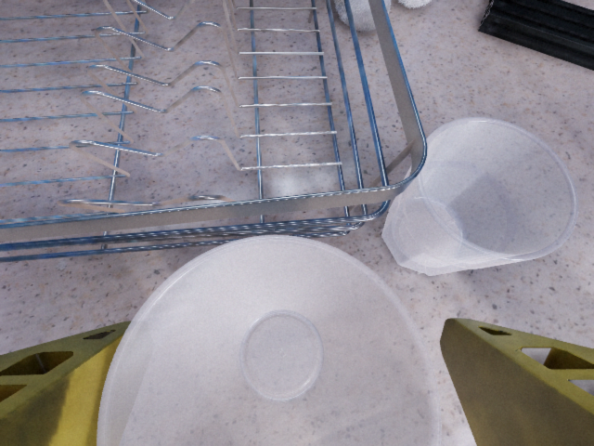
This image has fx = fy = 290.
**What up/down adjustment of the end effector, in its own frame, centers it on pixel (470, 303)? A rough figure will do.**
For the arm to point straight at pixel (470, 303), its up/down shift in the tool frame is 7 cm down.

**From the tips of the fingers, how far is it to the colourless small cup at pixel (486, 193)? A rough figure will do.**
The Euclidean distance from the gripper fingertips to the colourless small cup at pixel (486, 193) is 18 cm.

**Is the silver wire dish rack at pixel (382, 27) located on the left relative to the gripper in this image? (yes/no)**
No.

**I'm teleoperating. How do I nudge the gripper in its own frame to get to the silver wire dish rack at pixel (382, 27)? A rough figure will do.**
In the gripper's own frame, the offset from the fingertips to the silver wire dish rack at pixel (382, 27) is 5 cm to the right, 11 cm up and 12 cm forward.

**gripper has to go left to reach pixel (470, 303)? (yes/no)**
No.

